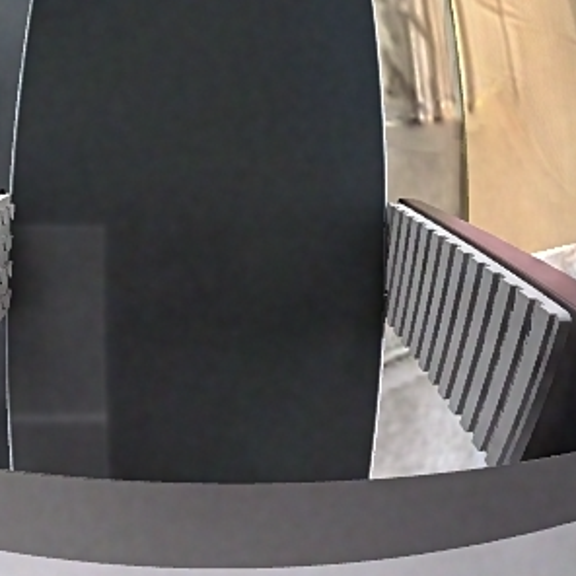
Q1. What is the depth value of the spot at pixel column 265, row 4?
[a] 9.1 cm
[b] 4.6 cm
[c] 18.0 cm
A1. [a]

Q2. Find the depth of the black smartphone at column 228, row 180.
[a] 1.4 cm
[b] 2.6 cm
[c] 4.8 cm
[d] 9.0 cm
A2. [d]

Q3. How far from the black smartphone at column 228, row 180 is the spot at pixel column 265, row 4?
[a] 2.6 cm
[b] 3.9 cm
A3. [b]

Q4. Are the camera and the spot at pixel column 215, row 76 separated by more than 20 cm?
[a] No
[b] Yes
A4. [a]

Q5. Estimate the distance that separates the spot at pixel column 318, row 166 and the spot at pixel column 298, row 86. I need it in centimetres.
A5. 1.6 cm.

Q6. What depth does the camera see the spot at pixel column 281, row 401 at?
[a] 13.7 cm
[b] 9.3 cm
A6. [b]

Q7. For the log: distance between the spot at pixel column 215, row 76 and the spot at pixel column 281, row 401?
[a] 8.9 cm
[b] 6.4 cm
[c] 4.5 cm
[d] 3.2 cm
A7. [b]

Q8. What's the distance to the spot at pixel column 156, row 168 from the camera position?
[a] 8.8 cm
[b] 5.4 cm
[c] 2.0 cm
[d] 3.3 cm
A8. [a]

